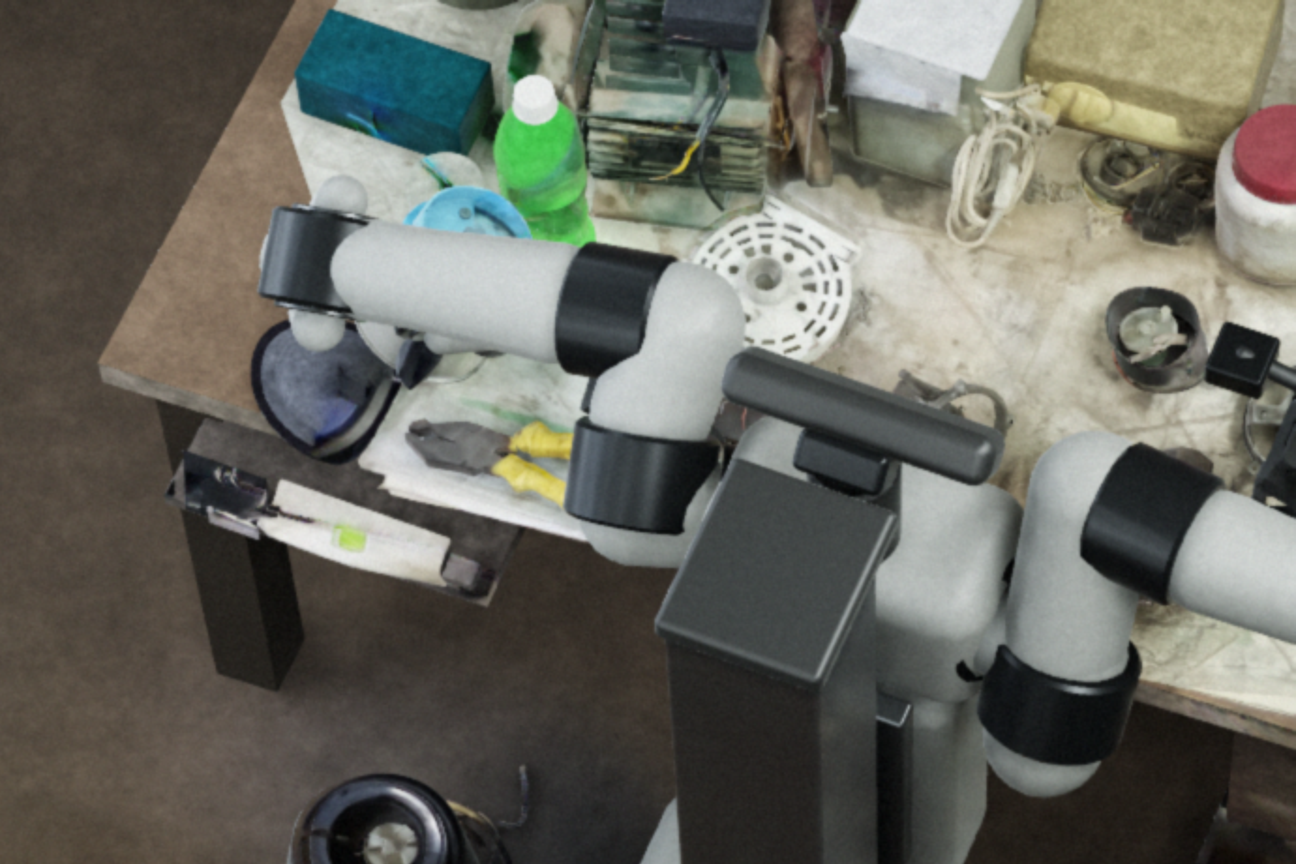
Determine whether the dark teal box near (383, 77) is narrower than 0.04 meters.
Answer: Nope.
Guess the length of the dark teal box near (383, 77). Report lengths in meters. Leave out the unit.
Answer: 0.15
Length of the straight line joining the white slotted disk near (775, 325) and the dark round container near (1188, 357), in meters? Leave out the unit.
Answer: 0.31
